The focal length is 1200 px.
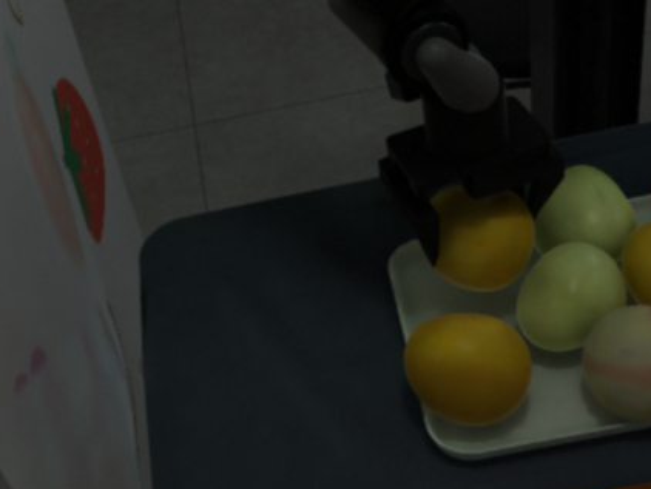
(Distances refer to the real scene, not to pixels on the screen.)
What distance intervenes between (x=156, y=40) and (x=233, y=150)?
0.464 m

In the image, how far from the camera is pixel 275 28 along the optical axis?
2.623m

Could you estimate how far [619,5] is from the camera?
128.6 cm

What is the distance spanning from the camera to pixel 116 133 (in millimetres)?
2414

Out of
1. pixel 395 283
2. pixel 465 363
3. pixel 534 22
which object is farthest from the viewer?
pixel 534 22

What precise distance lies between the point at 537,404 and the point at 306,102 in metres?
1.617

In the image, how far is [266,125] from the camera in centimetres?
237.0

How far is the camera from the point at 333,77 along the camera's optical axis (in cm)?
245.9

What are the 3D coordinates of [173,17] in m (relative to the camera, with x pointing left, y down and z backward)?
(0.346, -0.516, -2.710)

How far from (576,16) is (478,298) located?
18.11 inches

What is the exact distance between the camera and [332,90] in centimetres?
242.8

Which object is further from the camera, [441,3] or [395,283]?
[395,283]

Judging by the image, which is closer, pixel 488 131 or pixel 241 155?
pixel 488 131

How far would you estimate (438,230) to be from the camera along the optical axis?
33.41 inches

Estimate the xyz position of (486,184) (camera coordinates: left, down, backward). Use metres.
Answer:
(-0.111, -0.042, -0.830)

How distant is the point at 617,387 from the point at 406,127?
1.544 metres

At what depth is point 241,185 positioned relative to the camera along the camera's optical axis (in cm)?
224.3
